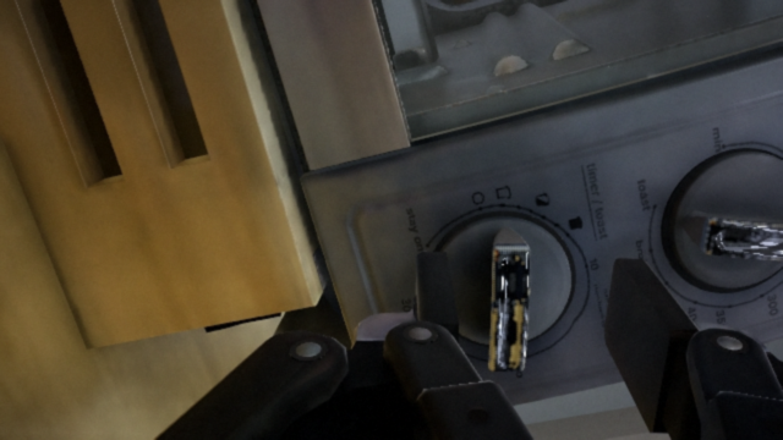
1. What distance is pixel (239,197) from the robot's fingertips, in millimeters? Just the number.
73
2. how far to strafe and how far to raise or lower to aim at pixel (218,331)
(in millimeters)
left by 99 / down by 62
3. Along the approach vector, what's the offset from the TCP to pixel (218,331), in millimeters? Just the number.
92
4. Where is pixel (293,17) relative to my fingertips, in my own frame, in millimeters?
left by 54 / up by 59 / forward by 21
